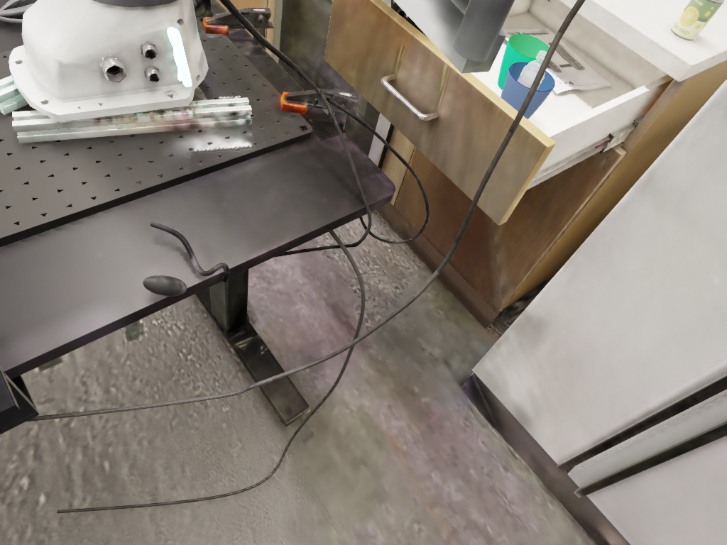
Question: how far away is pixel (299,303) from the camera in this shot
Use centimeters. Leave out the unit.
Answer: 139.7

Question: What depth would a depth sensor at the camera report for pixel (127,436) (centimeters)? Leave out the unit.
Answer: 111.0

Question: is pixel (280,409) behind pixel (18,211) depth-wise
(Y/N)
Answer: Y

